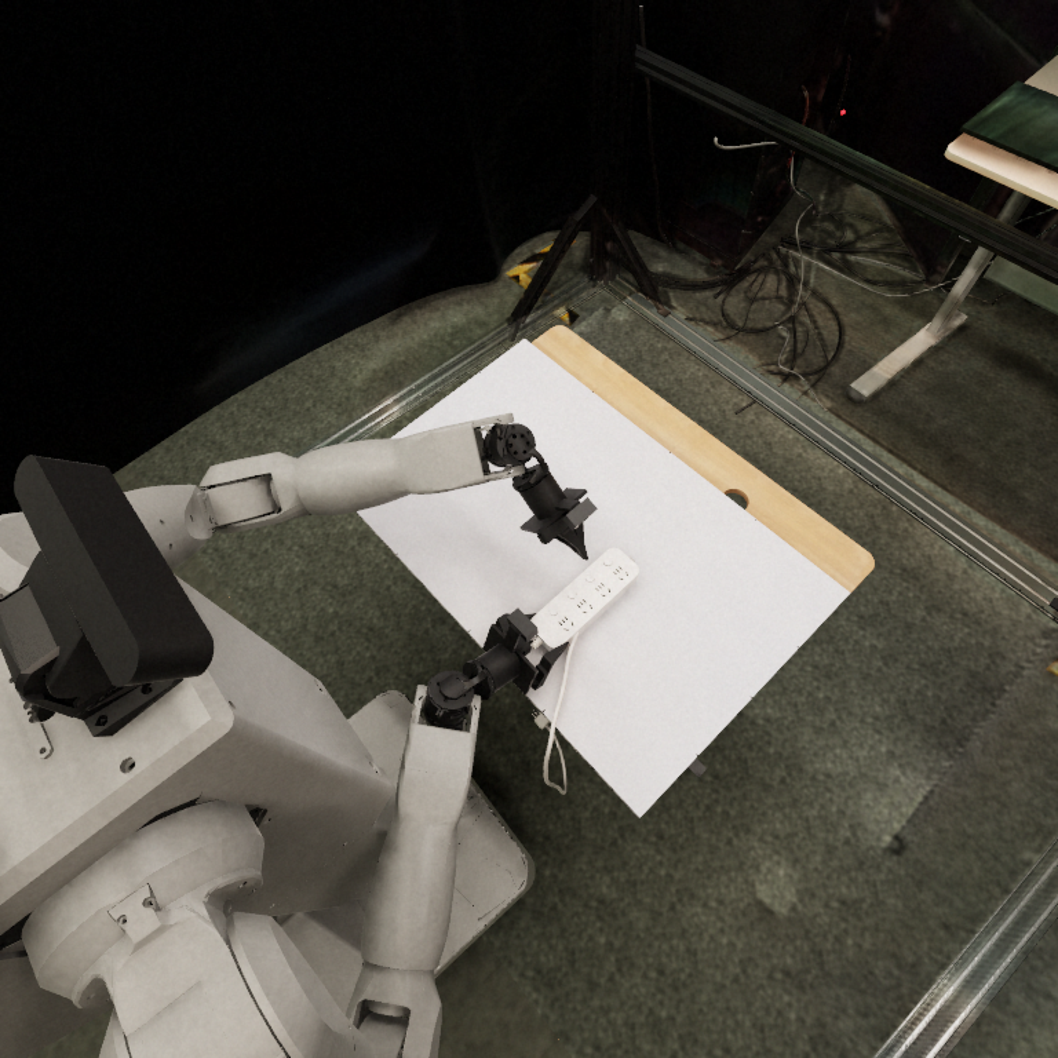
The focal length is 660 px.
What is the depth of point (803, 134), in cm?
151.5
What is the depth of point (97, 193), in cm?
163.2
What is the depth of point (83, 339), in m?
1.809
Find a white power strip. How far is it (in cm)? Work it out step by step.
Position in the image: (601, 587)
Edges: (567, 586), (596, 618)
Size in the image = sqrt((596 - 567)^2 + (618 - 586)^2) = 43 px
Physical size: about 7.0 cm
Distance = focal length * physical size / size in the image = 660 * 7.0 / 43 = 107.4 cm
